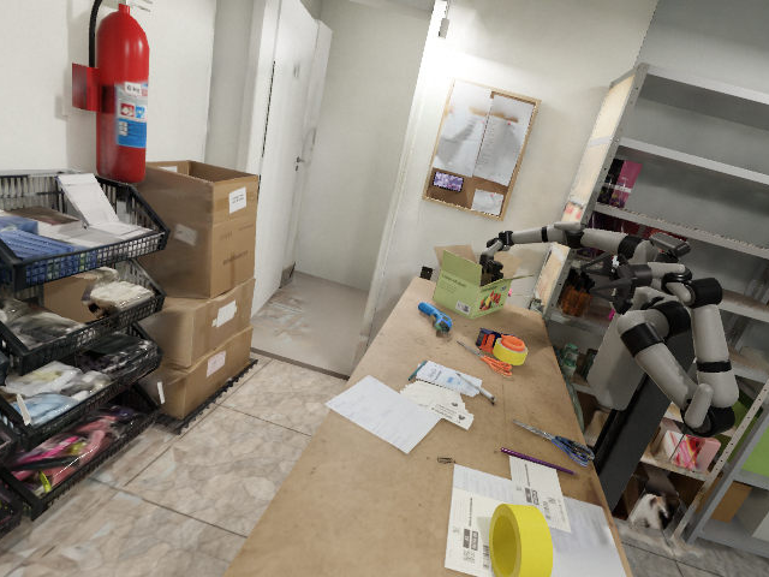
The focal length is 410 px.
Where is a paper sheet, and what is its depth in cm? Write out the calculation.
Location: (397, 416)
Edge pixels: (347, 390), (425, 435)
Apparent span = √((425 - 347)² + (435 - 390)²) = 90 px
Real span ≈ 20.7 cm
Depth = focal length × real span / apparent span = 410 × 20.7 / 90 = 94.3 cm
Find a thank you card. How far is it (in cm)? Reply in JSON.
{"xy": [437, 370], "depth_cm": 110.2}
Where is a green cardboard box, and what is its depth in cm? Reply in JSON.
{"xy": [453, 281], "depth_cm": 155.6}
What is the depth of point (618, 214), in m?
1.645
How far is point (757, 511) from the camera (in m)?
2.112
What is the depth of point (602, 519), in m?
0.758
